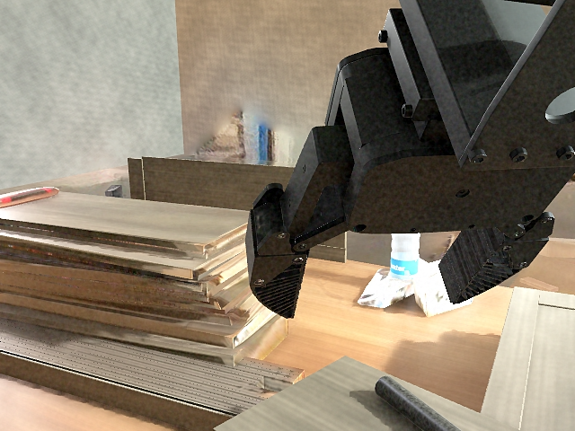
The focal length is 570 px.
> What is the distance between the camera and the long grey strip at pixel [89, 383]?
approximately 921 mm
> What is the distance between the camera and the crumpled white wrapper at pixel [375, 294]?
approximately 1279 mm
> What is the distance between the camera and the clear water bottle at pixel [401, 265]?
approximately 1323 mm
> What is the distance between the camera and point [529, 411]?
approximately 643 mm
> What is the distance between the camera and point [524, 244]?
approximately 276 mm
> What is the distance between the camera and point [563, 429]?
approximately 610 mm
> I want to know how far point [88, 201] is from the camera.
approximately 1241 mm
